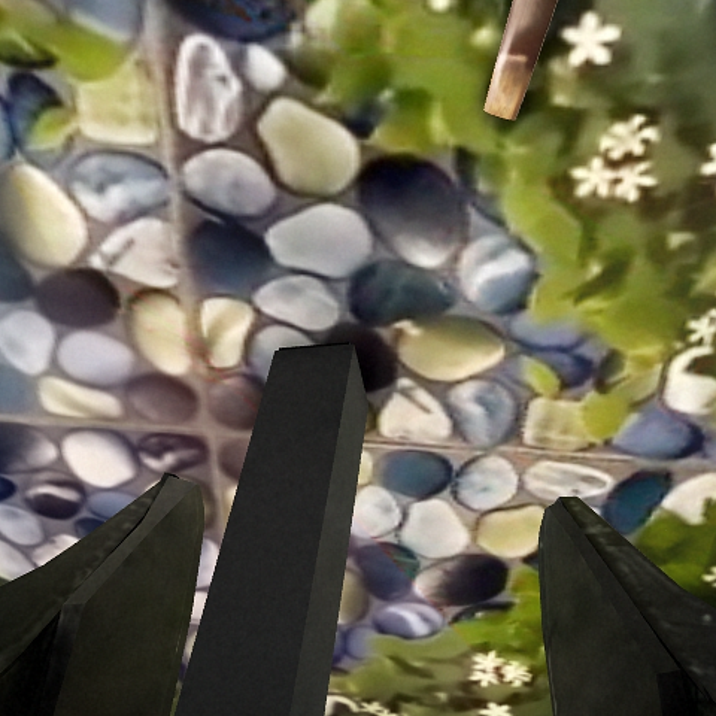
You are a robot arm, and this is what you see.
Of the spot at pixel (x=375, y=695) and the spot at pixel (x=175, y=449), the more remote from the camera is the spot at pixel (x=375, y=695).
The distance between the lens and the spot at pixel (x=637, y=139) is 42.1 centimeters.
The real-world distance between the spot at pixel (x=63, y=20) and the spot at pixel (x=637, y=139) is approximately 25.0 centimeters.
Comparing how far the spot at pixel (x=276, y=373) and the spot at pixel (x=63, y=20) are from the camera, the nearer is the spot at pixel (x=63, y=20).
